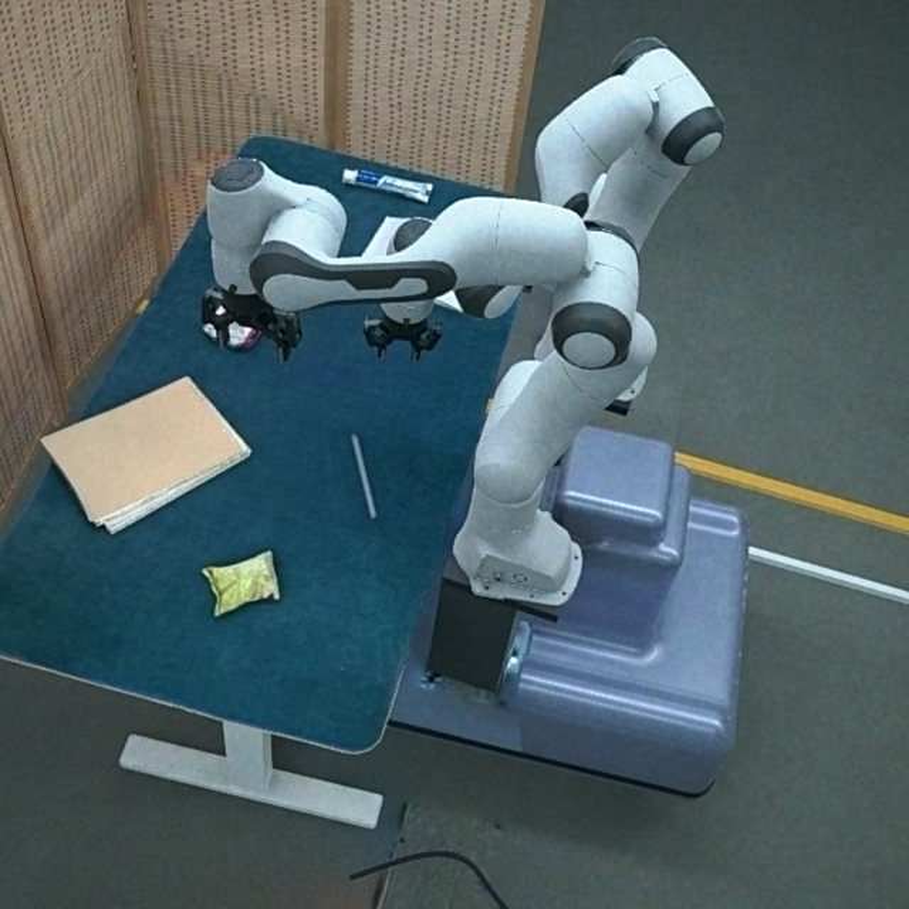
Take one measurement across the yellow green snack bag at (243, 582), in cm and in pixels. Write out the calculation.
True span ≈ 10.4 cm
Opposite edges: (214, 591), (275, 574)
Span in pixels = sqrt((275 - 214)^2 + (591 - 574)^2) = 63 px
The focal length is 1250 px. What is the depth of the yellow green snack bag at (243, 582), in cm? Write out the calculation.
Distance = focal length * true span / span in pixels = 1250 * 10.4 / 63 = 206.3 cm
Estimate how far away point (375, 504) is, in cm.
223.3
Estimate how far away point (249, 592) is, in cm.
207.4
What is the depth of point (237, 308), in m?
1.731
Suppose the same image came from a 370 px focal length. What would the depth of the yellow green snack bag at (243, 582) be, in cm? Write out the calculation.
Distance = focal length * true span / span in pixels = 370 * 10.4 / 63 = 61.1 cm
